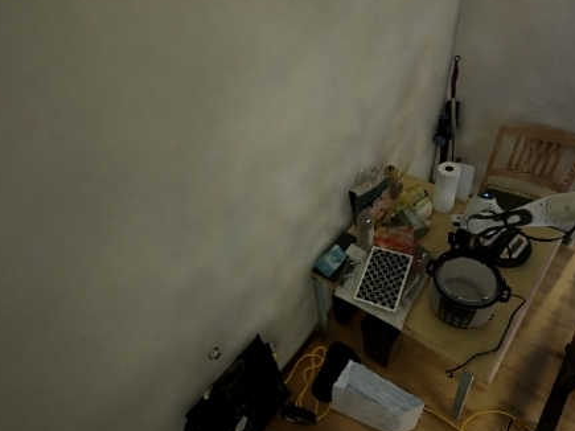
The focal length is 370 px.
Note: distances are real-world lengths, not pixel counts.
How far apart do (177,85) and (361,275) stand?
1.316 metres

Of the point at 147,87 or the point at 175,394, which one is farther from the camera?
the point at 175,394

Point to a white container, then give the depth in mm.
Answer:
[366,393], 2201 mm

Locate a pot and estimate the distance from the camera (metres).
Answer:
(469,283), 1.711 metres

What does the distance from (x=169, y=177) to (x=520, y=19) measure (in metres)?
2.031

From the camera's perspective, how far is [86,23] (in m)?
0.724

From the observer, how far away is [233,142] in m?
1.174

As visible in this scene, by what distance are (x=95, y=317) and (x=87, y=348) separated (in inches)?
4.04

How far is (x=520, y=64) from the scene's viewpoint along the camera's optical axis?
2118 mm

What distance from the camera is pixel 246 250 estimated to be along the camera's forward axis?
4.848 feet

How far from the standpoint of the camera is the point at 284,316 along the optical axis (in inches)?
79.07

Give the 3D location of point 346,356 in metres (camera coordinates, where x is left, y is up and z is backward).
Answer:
(-0.347, -0.825, -2.221)

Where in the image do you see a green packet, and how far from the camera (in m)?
(421, 226), 2.015 m

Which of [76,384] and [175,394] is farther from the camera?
[175,394]

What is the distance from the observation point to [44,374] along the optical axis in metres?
0.990

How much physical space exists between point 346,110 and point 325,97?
0.196 metres

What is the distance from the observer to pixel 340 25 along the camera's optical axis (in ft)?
4.417

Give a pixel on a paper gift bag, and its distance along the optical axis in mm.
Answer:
(370, 200), 1972 mm

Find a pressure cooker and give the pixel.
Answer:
[458,312]

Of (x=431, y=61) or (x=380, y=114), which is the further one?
(x=431, y=61)

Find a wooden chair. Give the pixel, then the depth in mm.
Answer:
(508, 197), 2454 mm

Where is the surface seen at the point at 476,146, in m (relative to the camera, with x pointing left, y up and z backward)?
(-1.315, 0.485, -2.637)

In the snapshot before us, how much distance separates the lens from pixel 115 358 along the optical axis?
1.170 m
